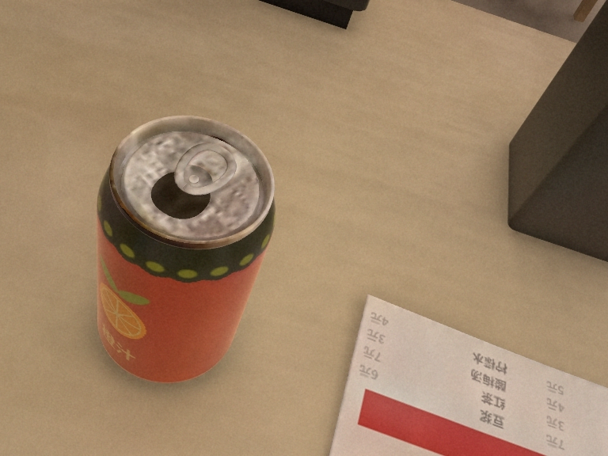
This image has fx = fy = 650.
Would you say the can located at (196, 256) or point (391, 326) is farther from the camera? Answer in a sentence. Comparing point (391, 326) and the can located at (196, 256), the more distant object is point (391, 326).
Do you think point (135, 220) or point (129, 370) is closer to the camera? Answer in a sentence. In the depth comparison of point (135, 220) and point (129, 370), the closer one is point (135, 220).
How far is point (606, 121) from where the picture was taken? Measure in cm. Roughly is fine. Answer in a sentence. Point (606, 121) has a depth from the camera of 33 centimeters.
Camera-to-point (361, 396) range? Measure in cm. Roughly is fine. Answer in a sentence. Point (361, 396) is at a depth of 31 centimeters.
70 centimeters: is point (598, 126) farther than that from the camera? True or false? false
